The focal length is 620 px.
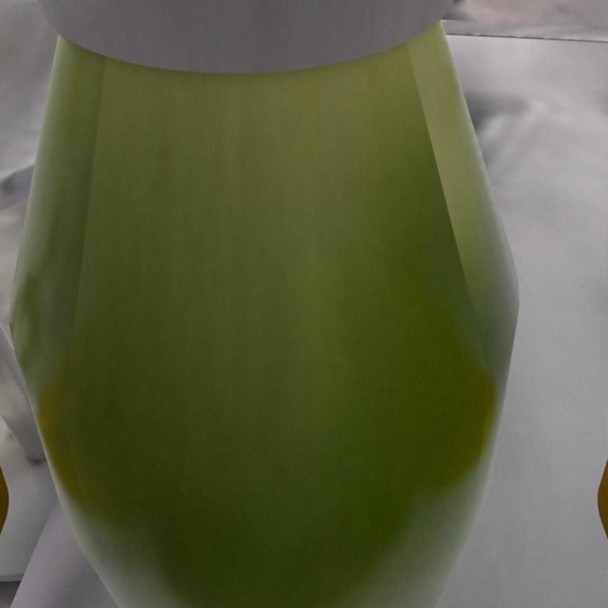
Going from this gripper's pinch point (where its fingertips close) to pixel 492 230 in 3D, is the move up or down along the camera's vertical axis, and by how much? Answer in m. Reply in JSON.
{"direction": "up", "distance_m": 0.033}

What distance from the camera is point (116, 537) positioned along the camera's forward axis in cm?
6.4

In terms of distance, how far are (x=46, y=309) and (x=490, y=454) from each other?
0.051 metres

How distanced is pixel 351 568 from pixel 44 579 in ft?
0.616

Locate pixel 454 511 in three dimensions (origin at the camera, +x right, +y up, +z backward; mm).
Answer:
(17, -23, -68)

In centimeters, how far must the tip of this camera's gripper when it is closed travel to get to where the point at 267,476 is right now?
4.7

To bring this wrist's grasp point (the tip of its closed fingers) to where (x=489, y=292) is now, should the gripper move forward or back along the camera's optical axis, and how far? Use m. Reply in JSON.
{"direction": "back", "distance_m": 0.040}

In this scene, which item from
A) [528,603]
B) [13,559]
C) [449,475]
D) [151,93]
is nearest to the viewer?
[151,93]

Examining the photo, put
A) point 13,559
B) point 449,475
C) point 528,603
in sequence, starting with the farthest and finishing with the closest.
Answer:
point 13,559 → point 528,603 → point 449,475

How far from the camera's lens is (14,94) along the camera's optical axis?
0.406 metres

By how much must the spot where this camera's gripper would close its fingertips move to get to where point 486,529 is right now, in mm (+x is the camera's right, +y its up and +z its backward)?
(67, -56, -126)

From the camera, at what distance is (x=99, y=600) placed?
0.206 m

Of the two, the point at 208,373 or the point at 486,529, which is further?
the point at 486,529

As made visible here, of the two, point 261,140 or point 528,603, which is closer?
point 261,140

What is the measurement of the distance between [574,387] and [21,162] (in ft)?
1.027

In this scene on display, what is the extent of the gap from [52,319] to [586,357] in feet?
0.884

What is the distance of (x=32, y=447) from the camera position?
0.814 metres

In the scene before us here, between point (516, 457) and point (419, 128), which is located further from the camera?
point (516, 457)

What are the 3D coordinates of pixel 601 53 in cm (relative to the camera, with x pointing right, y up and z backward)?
(23.4, 19.7, -48.6)

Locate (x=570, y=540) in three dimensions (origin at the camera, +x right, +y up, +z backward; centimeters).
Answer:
(9.5, -8.4, -22.0)

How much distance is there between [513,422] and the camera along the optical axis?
25.4 centimetres

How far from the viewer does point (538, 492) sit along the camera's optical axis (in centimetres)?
23.2

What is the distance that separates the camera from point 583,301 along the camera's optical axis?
30.1cm

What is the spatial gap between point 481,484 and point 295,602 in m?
0.026

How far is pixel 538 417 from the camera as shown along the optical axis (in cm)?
25.5

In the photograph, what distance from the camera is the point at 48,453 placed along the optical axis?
0.220ft

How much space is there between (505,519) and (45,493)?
732 millimetres
